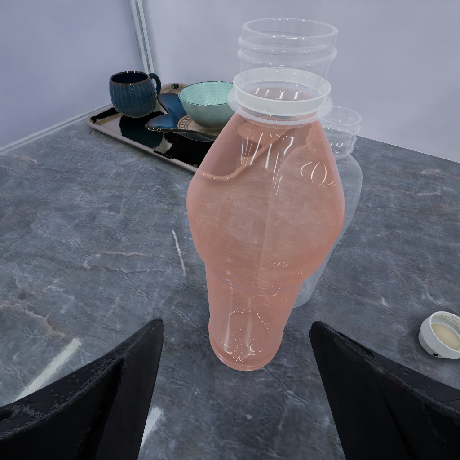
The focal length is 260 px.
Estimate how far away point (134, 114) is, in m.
0.496
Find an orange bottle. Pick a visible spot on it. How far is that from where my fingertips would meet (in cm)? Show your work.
Where the fingertips would meet: pixel (239, 319), depth ≈ 12.1 cm
Orange bottle: pixel (289, 188), depth ≈ 8.1 cm
Forward = object depth − fingertip depth = 8.1 − 12.1 = -4.0 cm
Right of the fingertips ≈ 1.4 cm
Down from the fingertips ≈ -5.5 cm
Distance = √(forward² + right² + down²) = √((-4.0)² + 1.4² + (-5.5)²) = 6.9 cm
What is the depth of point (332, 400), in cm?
10.5
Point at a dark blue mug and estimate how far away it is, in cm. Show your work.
Position in the image: (130, 97)
Edge pixels: (134, 70), (134, 117)
Size in pixels = 117 − 70 = 47 px
Real size ≈ 9.3 cm
Distance = focal length × real size ÷ size in pixels = 260 × 9.3 ÷ 47 = 51.4 cm
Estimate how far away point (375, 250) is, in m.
0.301
